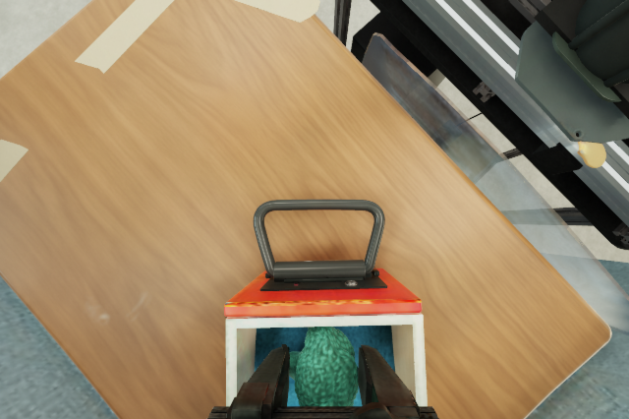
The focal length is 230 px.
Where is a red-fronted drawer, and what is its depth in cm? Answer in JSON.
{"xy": [377, 305], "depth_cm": 13.1}
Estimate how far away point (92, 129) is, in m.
0.225
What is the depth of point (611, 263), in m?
0.293
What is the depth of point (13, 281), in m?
0.220
